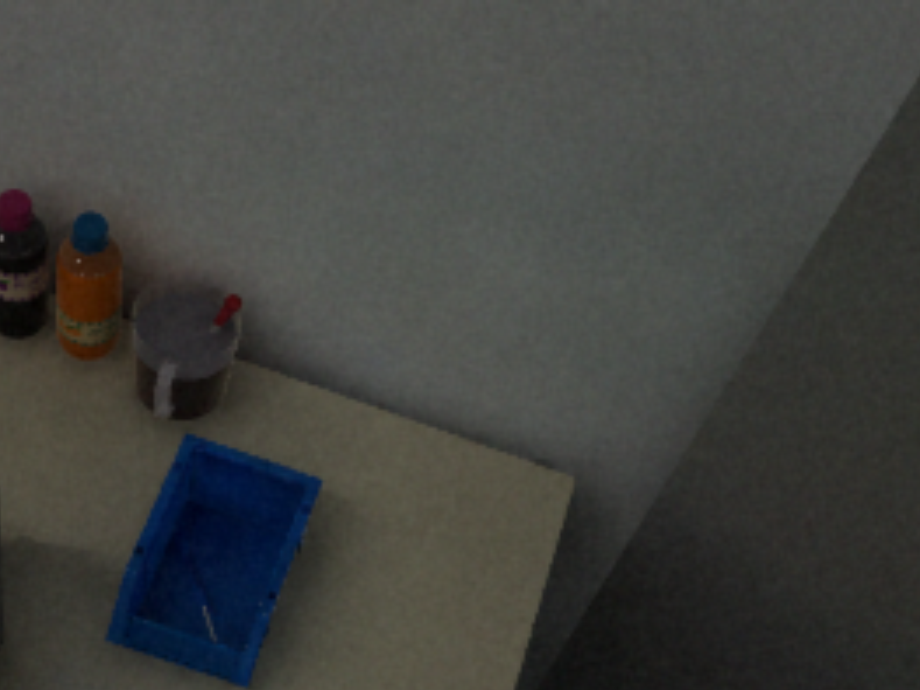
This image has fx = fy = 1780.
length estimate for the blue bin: 0.18 meters
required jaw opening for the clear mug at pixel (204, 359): 0.09 meters
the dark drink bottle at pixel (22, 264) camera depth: 1.51 meters
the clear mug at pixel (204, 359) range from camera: 1.53 meters
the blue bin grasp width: 0.12 meters
